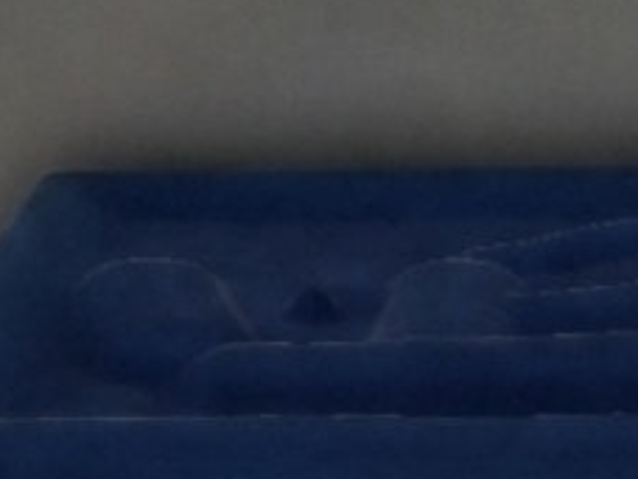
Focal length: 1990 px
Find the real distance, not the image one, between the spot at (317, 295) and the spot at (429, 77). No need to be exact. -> The straight-line distance between the spot at (317, 295) and the spot at (429, 77) is 3cm.
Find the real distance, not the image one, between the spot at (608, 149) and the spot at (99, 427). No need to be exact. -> The straight-line distance between the spot at (608, 149) and the spot at (99, 427) is 6cm.
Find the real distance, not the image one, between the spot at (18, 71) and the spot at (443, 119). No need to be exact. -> The straight-line distance between the spot at (18, 71) and the spot at (443, 119) is 3cm.
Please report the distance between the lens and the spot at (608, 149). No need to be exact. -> The estimated depth of the spot at (608, 149) from the camera is 15cm.
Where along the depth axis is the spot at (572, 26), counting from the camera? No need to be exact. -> The camera is separated from the spot at (572, 26) by 15cm.
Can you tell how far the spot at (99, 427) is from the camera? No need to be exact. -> The spot at (99, 427) is at a depth of 11cm.
